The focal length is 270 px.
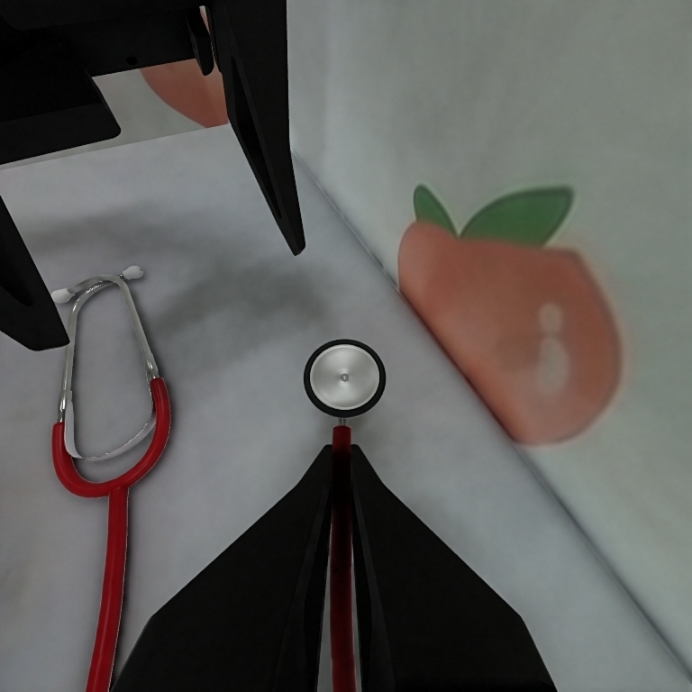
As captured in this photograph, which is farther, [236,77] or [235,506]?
[235,506]

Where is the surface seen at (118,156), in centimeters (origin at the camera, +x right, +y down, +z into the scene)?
(-31.4, -26.2, 37.0)

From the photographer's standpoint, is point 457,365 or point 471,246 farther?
point 457,365

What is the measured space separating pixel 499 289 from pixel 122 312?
28.7 cm

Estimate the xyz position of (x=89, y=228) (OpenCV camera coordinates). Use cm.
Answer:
(-27.7, -12.7, 29.1)

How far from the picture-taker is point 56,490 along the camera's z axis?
16.3cm

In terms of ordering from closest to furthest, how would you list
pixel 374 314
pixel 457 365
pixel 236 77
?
pixel 236 77 → pixel 457 365 → pixel 374 314

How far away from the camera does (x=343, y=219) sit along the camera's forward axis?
29.9 centimetres

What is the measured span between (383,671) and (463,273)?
0.518ft

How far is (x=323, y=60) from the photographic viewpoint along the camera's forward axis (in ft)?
0.691

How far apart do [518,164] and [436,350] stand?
12.8 cm

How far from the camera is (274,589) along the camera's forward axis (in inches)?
1.61

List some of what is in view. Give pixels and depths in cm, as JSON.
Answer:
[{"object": "red stethoscope", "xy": [67, 451], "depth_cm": 16.9}]

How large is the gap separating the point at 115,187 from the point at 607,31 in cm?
45.2

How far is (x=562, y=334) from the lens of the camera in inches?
4.59

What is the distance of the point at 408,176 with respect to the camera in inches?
6.38

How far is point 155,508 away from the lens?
15.7 centimetres

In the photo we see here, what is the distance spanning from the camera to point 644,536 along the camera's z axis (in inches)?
4.58
